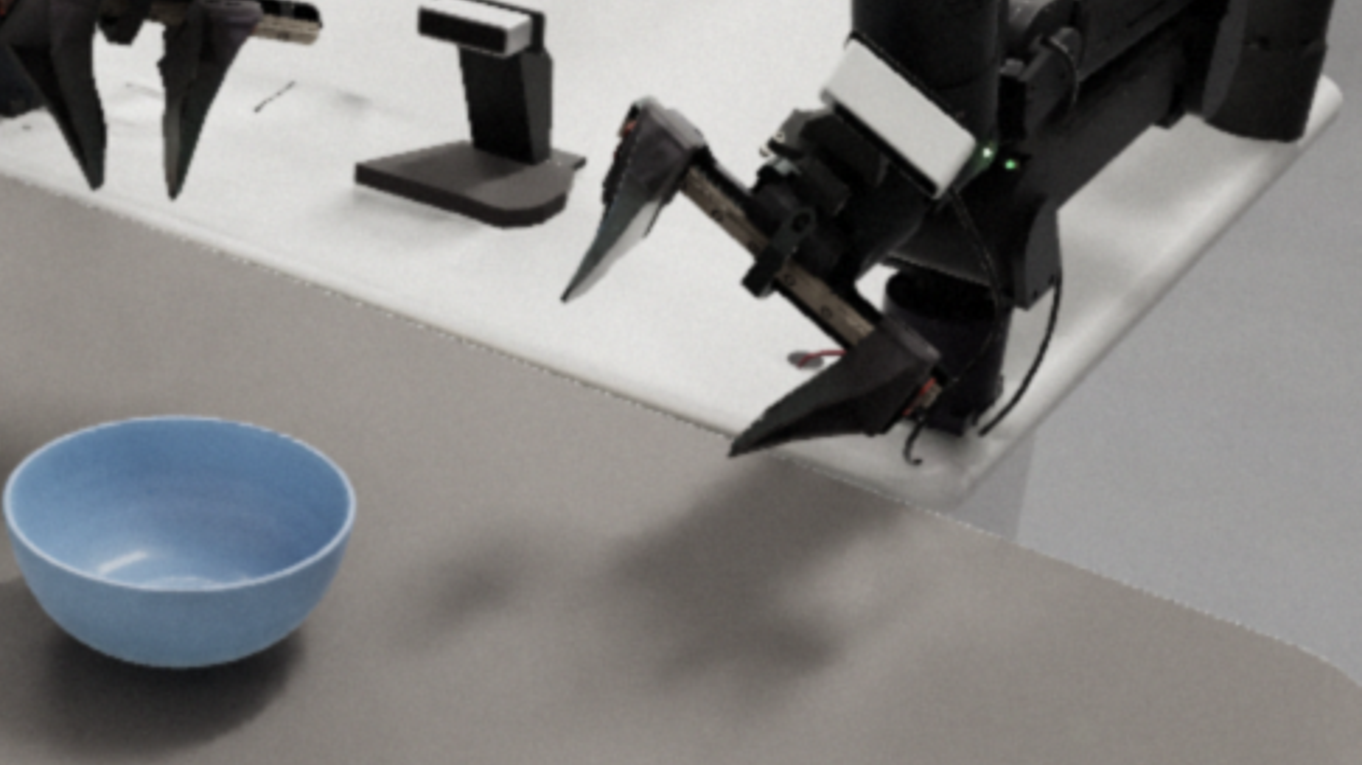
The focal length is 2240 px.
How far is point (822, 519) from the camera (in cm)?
99.2
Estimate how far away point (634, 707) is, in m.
0.86
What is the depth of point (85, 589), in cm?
80.8
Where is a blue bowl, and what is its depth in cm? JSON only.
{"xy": [211, 497], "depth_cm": 92.2}
